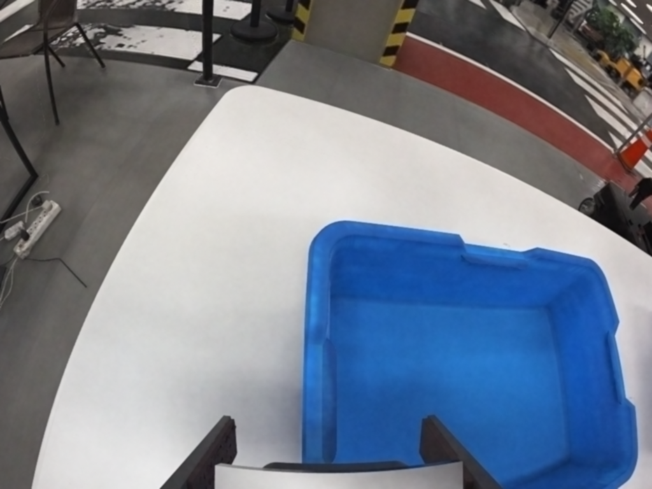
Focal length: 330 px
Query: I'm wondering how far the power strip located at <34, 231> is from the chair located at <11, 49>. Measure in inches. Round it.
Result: ~39 inches
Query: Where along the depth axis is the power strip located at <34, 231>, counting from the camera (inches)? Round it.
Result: ~36 inches
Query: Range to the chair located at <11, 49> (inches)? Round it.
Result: ~34 inches
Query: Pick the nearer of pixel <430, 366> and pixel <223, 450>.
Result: pixel <223, 450>
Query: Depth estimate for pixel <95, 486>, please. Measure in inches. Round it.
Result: ~6 inches
